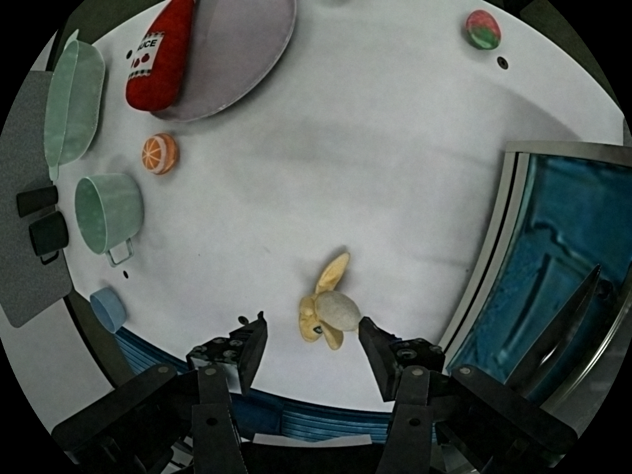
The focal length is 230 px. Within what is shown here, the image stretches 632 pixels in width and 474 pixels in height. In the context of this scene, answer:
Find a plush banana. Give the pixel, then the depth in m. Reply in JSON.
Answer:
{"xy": [315, 319], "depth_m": 0.260}

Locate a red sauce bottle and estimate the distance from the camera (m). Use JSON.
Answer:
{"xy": [156, 74], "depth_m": 0.172}

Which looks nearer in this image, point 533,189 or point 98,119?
point 533,189

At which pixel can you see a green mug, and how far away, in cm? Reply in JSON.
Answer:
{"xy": [110, 207], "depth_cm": 23.0}

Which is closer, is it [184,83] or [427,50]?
[427,50]

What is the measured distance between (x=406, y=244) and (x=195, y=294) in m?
0.334

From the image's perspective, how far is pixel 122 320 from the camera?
0.398 meters

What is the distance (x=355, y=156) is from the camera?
0.785 ft

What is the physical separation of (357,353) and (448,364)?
5.69 inches

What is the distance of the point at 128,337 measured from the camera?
1.665ft

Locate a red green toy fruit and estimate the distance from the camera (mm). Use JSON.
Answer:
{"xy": [475, 35], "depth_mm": 140}

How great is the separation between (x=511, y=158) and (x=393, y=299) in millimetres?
235

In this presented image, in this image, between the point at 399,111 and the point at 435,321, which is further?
the point at 435,321

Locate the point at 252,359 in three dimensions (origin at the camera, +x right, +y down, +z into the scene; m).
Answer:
(-0.031, 0.060, 0.097)

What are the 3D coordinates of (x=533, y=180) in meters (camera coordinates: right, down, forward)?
(0.213, -0.055, 0.147)

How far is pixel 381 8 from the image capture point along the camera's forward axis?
0.170 m

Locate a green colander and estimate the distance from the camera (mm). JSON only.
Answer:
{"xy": [81, 139], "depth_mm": 228}

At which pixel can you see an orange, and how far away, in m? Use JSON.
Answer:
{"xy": [154, 161], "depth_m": 0.236}

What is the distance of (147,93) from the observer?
0.579ft

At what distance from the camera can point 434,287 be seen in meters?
0.273

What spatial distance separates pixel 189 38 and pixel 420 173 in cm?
35.3

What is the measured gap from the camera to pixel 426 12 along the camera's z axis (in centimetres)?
16.0

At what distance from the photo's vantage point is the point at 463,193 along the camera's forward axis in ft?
0.755
